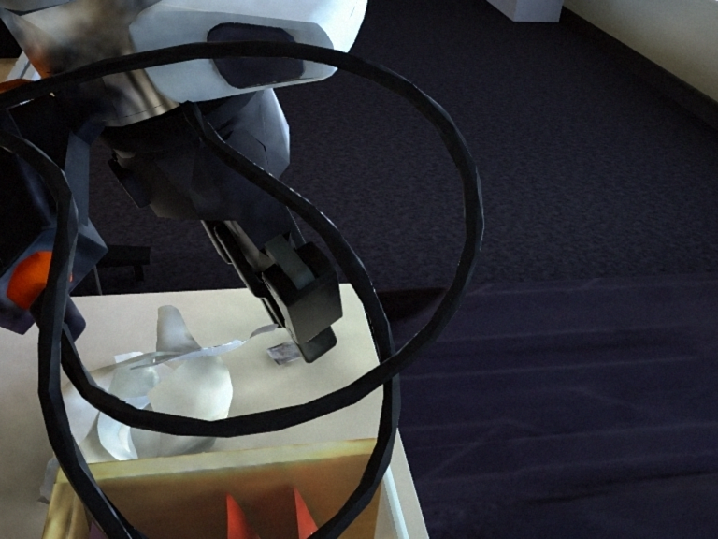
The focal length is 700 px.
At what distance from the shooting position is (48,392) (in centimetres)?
17.7

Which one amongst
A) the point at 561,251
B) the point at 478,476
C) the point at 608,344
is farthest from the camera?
the point at 561,251

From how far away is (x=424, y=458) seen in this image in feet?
4.798

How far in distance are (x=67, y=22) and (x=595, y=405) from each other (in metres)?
1.592

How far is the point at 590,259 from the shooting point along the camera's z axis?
2.164 meters

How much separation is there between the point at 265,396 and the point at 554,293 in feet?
5.673

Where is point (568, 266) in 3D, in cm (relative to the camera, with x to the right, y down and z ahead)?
(64.0, -1.0, 212.5)

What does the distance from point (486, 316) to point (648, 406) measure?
46.0cm

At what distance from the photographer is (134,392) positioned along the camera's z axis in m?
0.333

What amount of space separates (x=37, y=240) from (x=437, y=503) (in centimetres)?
127.3

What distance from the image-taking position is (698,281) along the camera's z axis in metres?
2.096

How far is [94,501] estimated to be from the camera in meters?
0.176

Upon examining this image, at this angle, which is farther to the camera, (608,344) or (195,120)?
(608,344)

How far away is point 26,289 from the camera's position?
0.713 feet

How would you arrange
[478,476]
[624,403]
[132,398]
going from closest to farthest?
[132,398] < [478,476] < [624,403]

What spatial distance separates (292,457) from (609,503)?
1.348m

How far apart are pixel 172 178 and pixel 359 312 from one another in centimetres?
19.2

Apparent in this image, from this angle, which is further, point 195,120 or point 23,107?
point 23,107

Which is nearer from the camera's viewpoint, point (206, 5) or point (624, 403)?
point (206, 5)

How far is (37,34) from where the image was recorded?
23.3 cm

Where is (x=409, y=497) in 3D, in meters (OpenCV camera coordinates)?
(0.024, 0.108, 0.330)

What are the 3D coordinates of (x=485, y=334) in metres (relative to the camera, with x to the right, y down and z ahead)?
(0.331, 0.170, 1.821)

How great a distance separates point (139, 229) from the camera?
2148 millimetres
